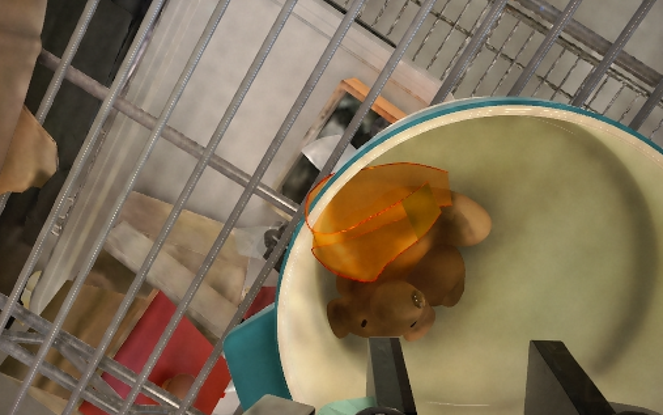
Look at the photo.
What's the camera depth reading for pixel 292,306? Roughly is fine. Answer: I'd estimate 20 cm.
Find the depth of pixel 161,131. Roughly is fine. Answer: Its depth is about 25 cm.
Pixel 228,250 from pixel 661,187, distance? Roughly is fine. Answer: About 48 cm apart.
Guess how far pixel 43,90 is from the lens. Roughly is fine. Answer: Pixel 43,90 sits about 63 cm away.
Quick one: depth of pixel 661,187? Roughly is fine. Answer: Around 20 cm.
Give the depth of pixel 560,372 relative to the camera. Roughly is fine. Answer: 15 cm or so.
